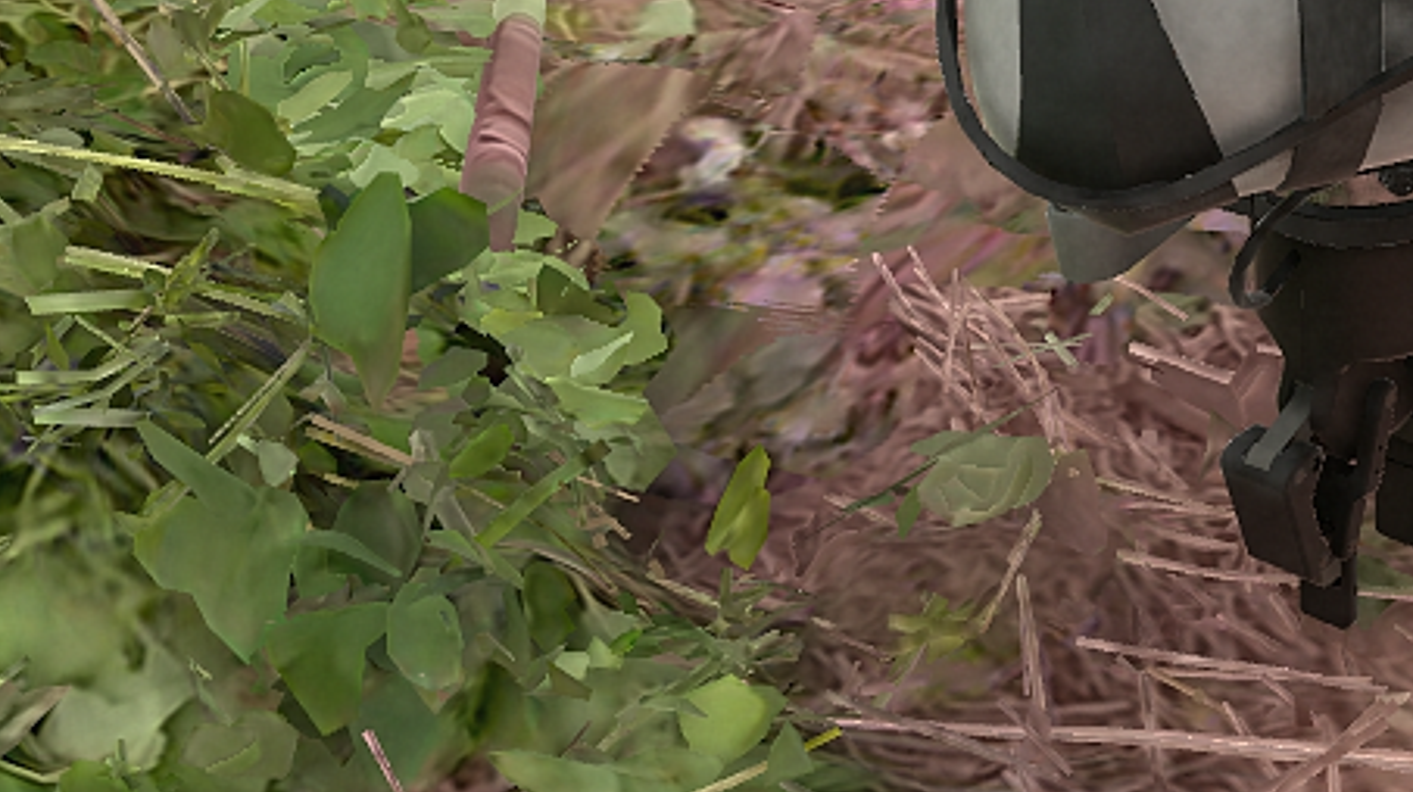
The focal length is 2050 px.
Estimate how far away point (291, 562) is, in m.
0.737
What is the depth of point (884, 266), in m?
0.978
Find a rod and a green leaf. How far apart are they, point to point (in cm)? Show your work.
Rod: at (519, 51), depth ≈ 108.0 cm
Green leaf: at (984, 469), depth ≈ 78.8 cm
Difference in the image plane ≈ 33.9 cm
Depth difference = 108.0 - 78.8 = 29.2 cm
Distance = sqrt(difference in the image plane^2 + depth difference^2) = sqrt(33.9^2 + 29.2^2) = 44.7 cm
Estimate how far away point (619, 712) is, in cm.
74.6
